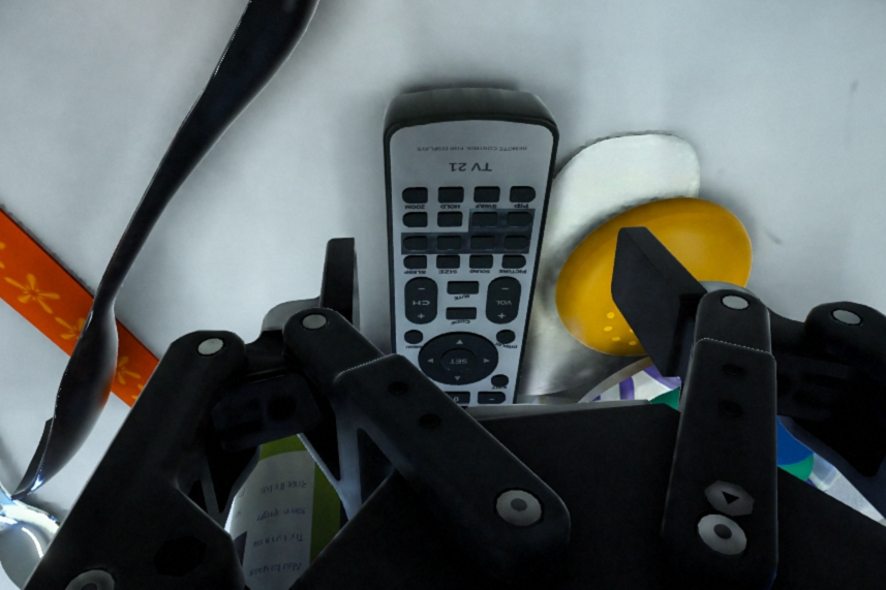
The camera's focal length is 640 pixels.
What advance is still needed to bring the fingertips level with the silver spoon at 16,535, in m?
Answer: about 0.081m
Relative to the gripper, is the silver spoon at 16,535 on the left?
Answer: yes
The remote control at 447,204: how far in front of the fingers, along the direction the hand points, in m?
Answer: about 0.020m
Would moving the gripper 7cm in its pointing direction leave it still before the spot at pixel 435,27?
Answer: no
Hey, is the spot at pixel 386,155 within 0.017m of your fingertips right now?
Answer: no
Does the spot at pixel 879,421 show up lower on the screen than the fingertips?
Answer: yes
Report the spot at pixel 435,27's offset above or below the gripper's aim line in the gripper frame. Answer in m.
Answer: up by 0.053m
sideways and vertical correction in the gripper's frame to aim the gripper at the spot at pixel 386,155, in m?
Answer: left by 0.025m; up by 0.022m
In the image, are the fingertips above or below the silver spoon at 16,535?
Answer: above
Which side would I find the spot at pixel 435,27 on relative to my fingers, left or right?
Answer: left
